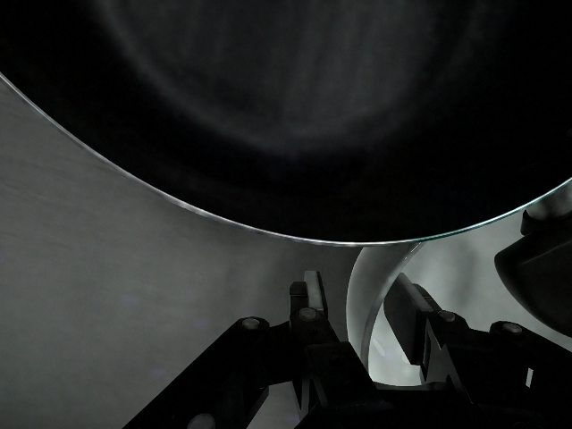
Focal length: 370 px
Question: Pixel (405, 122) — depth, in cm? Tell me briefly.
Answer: From the lens, pixel (405, 122) is about 20.4cm away.

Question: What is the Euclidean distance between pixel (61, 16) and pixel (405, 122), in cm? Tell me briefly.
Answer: The 3D distance between pixel (61, 16) and pixel (405, 122) comes to 17.0cm.

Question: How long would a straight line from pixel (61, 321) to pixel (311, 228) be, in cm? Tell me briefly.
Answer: The distance of pixel (61, 321) from pixel (311, 228) is about 16.3cm.

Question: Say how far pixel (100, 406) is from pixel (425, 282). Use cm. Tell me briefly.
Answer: A string stretched from pixel (100, 406) to pixel (425, 282) would measure 21.0cm.

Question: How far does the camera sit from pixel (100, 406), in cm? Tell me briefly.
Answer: The camera sees pixel (100, 406) at a depth of 21.4cm.

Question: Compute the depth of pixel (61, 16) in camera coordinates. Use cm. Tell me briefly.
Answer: Along the camera's viewing axis, pixel (61, 16) is 15.0cm out.

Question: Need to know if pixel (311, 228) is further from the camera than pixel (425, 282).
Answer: nope

